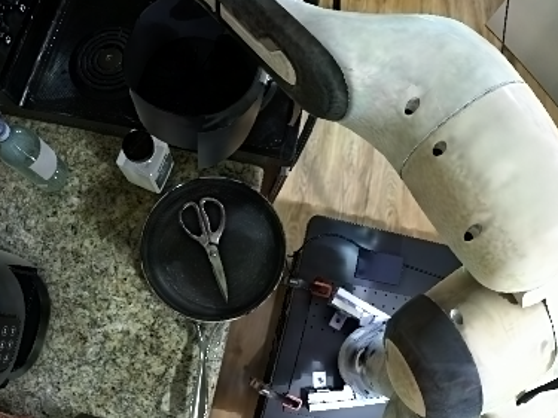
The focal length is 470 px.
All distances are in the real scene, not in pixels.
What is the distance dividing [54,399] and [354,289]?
673 mm

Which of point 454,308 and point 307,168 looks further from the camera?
point 307,168

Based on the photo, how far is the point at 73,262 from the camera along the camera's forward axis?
85.6cm

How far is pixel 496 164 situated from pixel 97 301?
2.603 feet

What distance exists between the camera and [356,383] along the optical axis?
874 mm

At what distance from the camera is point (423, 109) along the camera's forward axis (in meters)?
0.264

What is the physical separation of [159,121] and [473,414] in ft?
1.697

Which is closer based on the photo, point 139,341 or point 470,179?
point 470,179

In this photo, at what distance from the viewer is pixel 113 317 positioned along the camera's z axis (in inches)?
33.31

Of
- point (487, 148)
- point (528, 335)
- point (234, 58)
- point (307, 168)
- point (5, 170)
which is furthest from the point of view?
point (307, 168)

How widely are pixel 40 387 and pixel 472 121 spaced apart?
890 millimetres

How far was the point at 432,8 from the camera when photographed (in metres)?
2.195

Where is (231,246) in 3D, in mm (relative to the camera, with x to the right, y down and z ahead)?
(-91, 72, 899)

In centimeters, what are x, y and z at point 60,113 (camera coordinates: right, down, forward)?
(-43.6, -19.1, 85.2)

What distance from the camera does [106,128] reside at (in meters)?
0.896

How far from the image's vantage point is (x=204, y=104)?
737mm

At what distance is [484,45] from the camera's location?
270 millimetres
